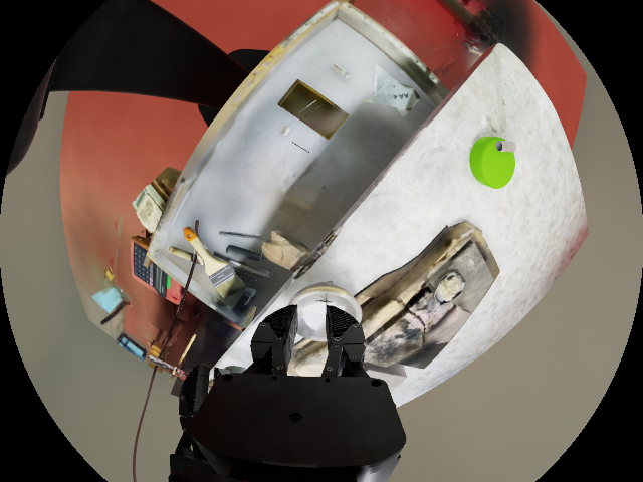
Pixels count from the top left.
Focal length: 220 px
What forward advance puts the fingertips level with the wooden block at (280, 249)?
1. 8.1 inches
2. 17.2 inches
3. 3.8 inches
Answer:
3.
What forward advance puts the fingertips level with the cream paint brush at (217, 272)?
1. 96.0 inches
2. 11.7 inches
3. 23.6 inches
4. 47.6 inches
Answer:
2.
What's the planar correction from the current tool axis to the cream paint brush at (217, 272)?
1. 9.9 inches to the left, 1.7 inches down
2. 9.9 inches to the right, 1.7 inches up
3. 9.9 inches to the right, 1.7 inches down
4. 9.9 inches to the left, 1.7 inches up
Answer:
1.
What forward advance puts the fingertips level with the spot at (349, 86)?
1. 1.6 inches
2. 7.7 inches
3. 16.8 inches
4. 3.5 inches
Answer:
2.
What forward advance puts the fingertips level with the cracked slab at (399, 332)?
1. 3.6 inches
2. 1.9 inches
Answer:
2.
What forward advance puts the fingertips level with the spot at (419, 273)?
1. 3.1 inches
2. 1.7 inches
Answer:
2.
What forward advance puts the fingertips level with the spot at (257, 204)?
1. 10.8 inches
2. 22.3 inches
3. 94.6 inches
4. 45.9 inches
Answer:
1.
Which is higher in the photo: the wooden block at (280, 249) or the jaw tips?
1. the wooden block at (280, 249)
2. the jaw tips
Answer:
1.
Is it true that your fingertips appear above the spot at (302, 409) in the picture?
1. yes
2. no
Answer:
1.
